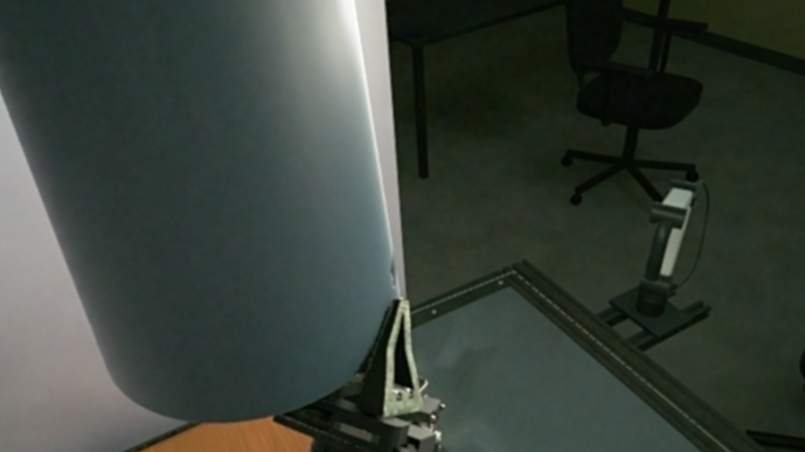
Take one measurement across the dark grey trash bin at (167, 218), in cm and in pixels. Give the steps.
Actual size ≈ 18.4 cm
Opposite edges: (27, 161), (370, 106)
Size in pixels = √((370 − 27)² + (161 − 106)²) = 347 px
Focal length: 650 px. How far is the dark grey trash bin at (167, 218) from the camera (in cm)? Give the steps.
Distance = focal length × actual size / size in pixels = 650 × 18.4 / 347 = 34.5 cm
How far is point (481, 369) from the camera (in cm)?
134.1
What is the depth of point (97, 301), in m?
0.377
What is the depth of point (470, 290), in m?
1.532
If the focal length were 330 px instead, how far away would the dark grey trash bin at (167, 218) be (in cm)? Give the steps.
Distance = focal length × actual size / size in pixels = 330 × 18.4 / 347 = 17.5 cm
